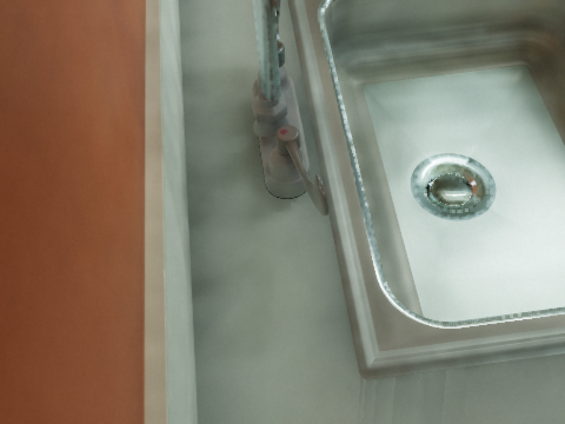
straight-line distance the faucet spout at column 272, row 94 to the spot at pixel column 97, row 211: 0.261 meters
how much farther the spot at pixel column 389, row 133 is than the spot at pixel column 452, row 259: 0.098 meters
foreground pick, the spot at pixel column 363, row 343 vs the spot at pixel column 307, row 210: The spot at pixel column 363, row 343
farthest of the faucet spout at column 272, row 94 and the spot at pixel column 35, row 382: The faucet spout at column 272, row 94
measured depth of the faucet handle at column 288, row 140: 0.521 meters
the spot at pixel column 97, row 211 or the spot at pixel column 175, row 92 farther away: The spot at pixel column 175, row 92
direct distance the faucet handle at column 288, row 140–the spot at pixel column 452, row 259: 0.237 meters
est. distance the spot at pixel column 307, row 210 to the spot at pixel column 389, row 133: 0.232 meters
